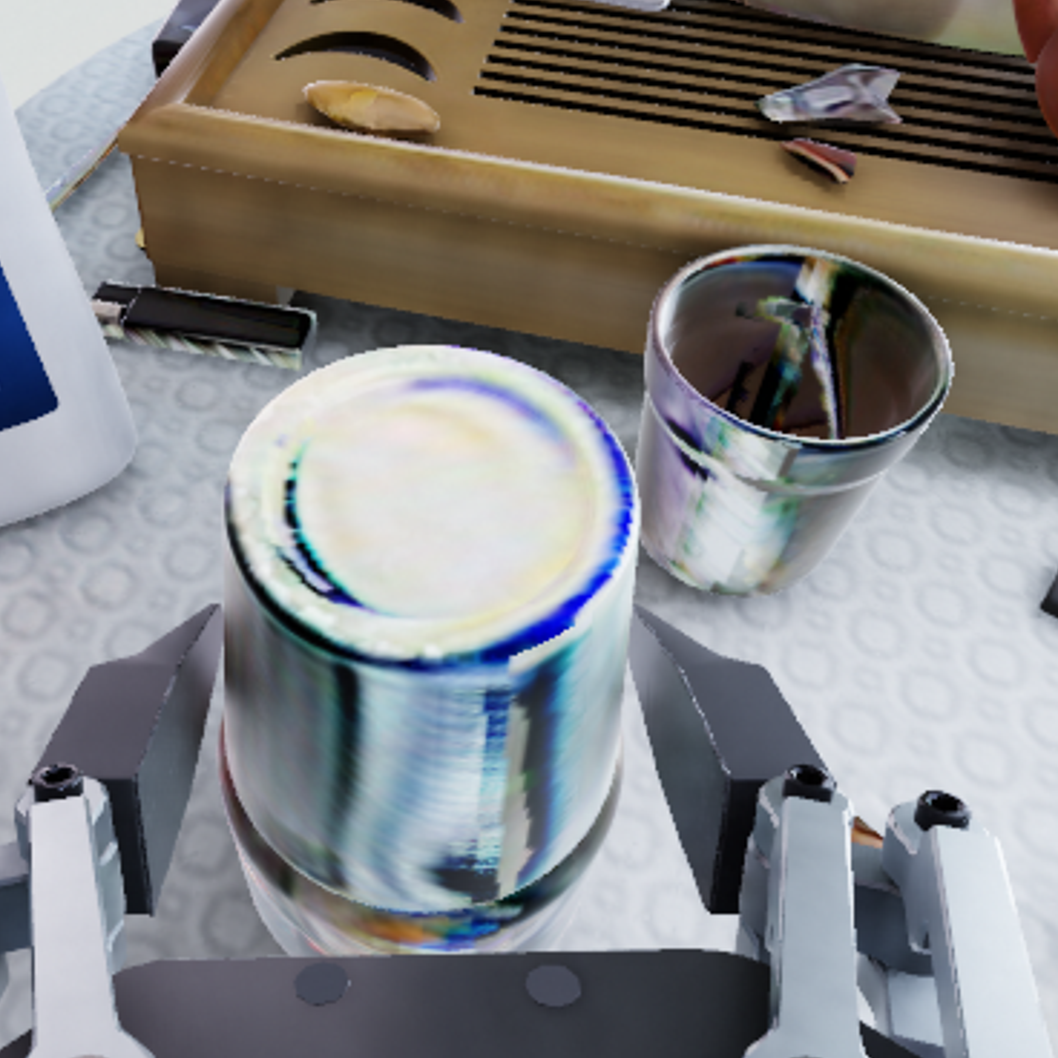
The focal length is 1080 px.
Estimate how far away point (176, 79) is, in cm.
33.6
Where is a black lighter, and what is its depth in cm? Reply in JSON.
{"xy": [242, 320], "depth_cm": 35.8}
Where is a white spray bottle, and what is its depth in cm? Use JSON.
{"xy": [24, 412], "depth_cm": 28.5}
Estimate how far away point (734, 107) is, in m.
0.340
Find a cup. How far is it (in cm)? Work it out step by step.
Pixel: (769, 487)
Endpoints: (646, 548), (865, 266)
Span in pixels = sqrt((865 - 646)^2 + (548 - 266)^2) = 357 px
True span ≈ 9.3 cm
Distance from the camera = focal length * true span / span in pixels = 1080 * 9.3 / 357 = 28.1 cm
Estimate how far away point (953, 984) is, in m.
0.086
